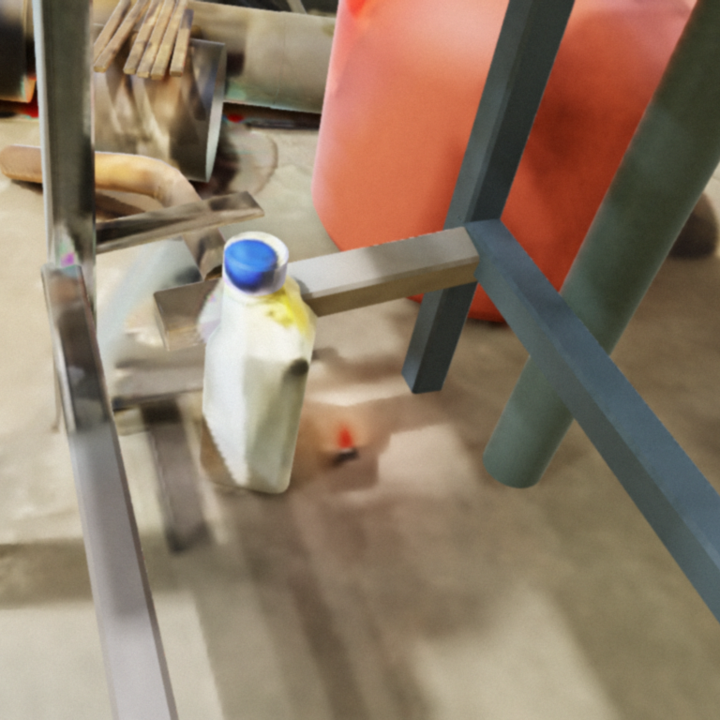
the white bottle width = 6 cm
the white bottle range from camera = 53 cm
